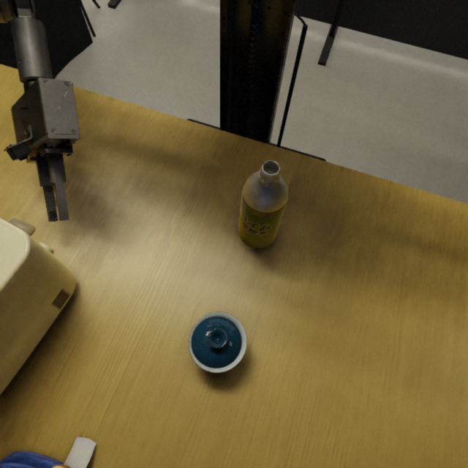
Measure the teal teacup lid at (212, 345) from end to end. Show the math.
Real size ≈ 7.1 cm
Edges: (198, 360), (234, 324)
Size in the image = √((234 − 198)² + (360 − 324)²) = 51 px
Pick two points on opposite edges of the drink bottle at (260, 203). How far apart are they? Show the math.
Real size ≈ 6.3 cm
Edges: (241, 197), (283, 211)
Size in the image = √((283 − 241)² + (211 − 197)²) = 44 px
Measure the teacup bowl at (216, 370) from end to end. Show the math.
Real size ≈ 8.4 cm
Edges: (217, 311), (217, 372)
Size in the image = 372 − 311 = 61 px
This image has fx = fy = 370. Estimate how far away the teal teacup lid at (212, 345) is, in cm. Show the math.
Distance = focal length × real size / size in the image = 370 × 7.1 / 51 = 51.5 cm
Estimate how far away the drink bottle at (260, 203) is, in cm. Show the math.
Distance = focal length × real size / size in the image = 370 × 6.3 / 44 = 53.0 cm
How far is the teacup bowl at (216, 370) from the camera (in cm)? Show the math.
Distance = focal length × real size / size in the image = 370 × 8.4 / 61 = 51.0 cm
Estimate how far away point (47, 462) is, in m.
0.497
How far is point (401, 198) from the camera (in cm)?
69.6
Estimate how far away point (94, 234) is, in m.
0.643
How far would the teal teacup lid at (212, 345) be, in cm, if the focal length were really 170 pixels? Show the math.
Distance = focal length × real size / size in the image = 170 × 7.1 / 51 = 23.7 cm
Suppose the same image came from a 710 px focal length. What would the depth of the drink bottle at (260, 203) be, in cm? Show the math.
Distance = focal length × real size / size in the image = 710 × 6.3 / 44 = 101.7 cm
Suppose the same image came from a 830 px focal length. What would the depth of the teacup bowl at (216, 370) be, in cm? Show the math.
Distance = focal length × real size / size in the image = 830 × 8.4 / 61 = 114.3 cm
